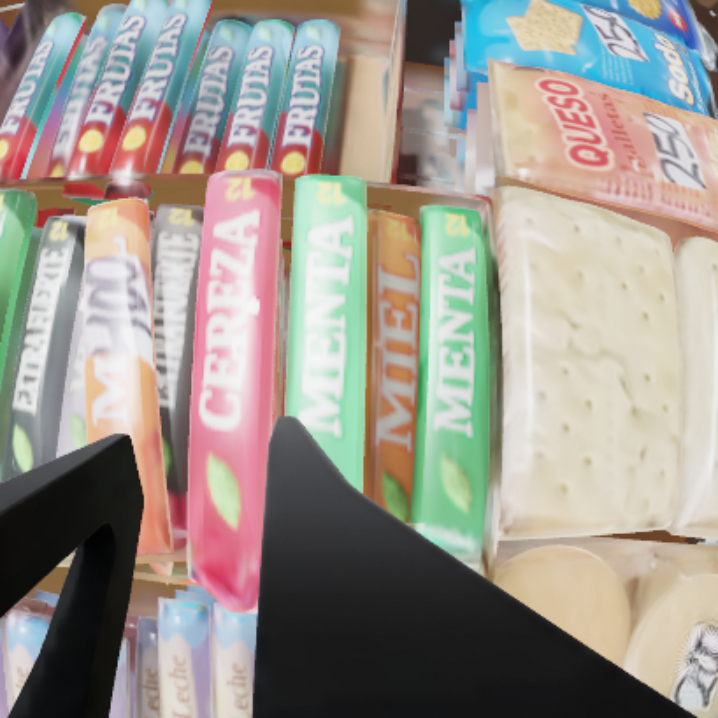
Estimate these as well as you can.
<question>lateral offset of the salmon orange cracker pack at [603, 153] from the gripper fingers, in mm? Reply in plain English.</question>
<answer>It comes to 111 mm right.</answer>
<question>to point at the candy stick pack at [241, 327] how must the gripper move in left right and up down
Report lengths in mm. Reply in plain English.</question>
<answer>Approximately 1 mm right and 5 mm up.</answer>
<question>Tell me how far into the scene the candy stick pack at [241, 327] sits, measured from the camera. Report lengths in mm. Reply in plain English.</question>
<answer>Its depth is about 118 mm.</answer>
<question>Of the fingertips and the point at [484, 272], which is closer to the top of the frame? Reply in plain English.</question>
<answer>The point at [484, 272] is closer to the top edge than the fingertips.</answer>
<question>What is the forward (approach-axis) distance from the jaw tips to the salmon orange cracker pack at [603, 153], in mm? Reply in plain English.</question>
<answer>98 mm more.</answer>
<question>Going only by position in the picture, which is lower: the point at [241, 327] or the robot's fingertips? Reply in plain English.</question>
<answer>In the picture, the robot's fingertips appear lower than the point at [241, 327].</answer>
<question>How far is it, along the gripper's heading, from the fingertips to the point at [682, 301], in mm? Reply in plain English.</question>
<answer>77 mm forward.</answer>
